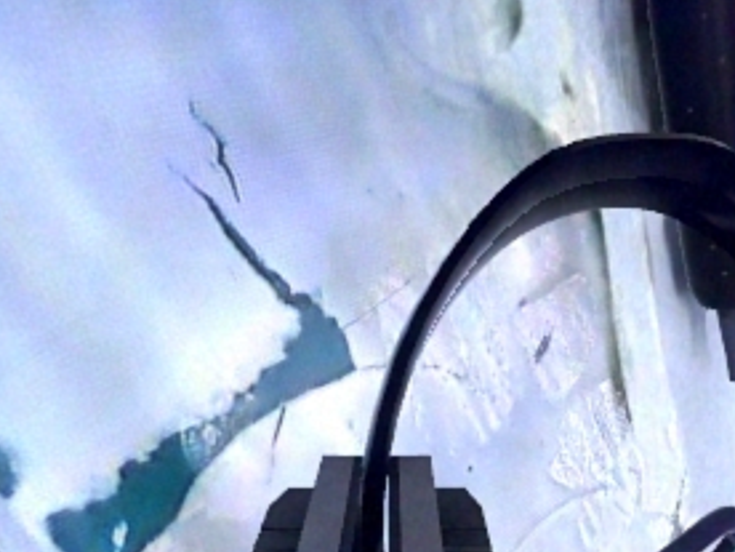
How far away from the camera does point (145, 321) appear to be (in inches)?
5.73

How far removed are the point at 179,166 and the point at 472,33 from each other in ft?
0.32

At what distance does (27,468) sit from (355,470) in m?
0.08

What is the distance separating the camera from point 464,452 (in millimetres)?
220

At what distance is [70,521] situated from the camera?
142 millimetres

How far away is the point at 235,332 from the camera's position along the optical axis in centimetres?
15.9

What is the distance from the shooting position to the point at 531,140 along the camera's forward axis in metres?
0.21

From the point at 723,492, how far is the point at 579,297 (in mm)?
233

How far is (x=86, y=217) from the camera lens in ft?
0.44

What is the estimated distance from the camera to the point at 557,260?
0.23 meters

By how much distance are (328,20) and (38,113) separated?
0.07 metres

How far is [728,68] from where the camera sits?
0.731 feet

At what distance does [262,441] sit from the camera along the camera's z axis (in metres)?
0.17

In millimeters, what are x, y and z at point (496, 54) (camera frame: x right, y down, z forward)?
(41, -66, 196)

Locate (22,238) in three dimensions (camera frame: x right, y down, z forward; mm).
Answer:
(-67, -6, 129)

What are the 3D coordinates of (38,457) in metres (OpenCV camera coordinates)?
(-0.070, 0.040, 0.136)
